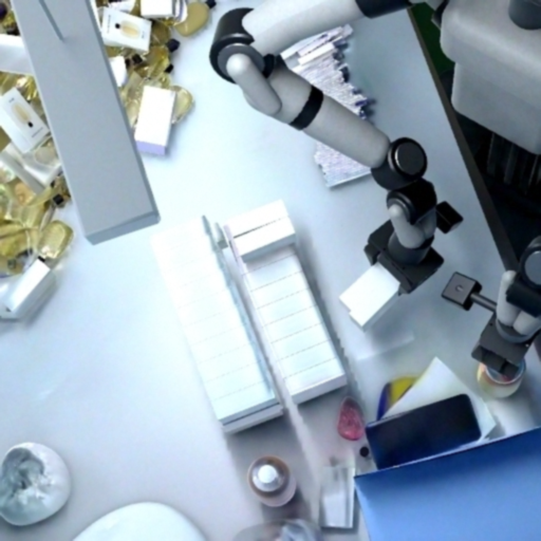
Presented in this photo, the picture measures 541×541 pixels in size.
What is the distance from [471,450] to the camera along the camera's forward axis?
7.804 feet

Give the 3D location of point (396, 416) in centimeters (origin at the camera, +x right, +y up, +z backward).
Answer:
(19.1, -22.1, -250.0)

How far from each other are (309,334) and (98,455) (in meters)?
0.390

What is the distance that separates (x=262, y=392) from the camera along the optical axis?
7.848 ft

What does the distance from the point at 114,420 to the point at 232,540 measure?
0.278 m

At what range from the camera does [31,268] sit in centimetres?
261.9

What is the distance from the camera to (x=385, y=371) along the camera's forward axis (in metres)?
2.595

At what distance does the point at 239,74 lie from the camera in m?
2.180

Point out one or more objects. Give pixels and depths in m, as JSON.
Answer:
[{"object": "white perfume box", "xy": [146, 129], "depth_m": 2.665}]

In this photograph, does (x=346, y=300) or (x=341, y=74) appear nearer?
(x=346, y=300)

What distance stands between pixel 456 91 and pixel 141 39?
0.559m

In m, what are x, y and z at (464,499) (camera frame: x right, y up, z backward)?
(0.277, -0.326, -2.364)

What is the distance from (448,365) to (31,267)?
67.5 cm

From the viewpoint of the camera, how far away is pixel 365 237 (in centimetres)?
264.6

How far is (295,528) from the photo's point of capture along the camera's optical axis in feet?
8.180

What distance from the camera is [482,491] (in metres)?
2.364

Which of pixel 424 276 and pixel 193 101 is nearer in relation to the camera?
pixel 424 276
